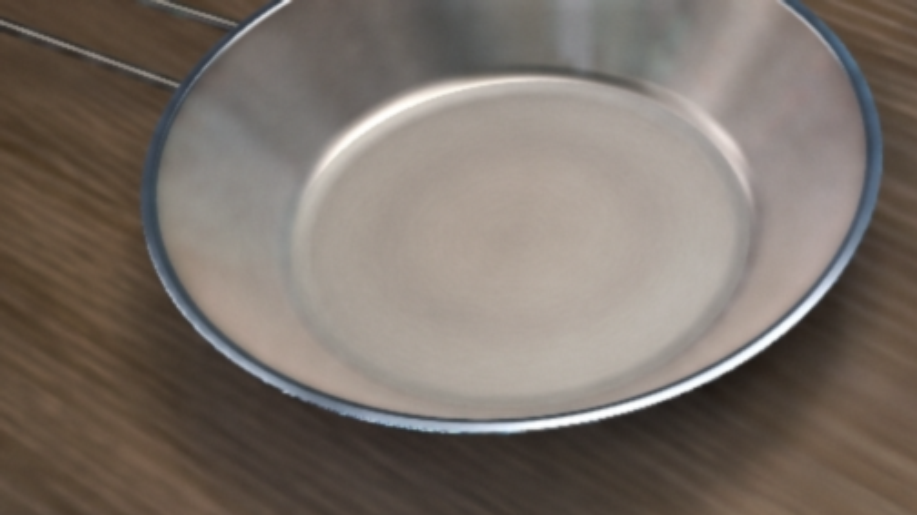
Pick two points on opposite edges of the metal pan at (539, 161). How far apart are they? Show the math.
Actual size ~ 13.1 cm
Edges: (141, 217), (871, 217)
Apparent size = 871 - 141 = 730 px
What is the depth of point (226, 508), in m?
0.31
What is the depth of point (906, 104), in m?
0.37
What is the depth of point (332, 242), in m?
0.35
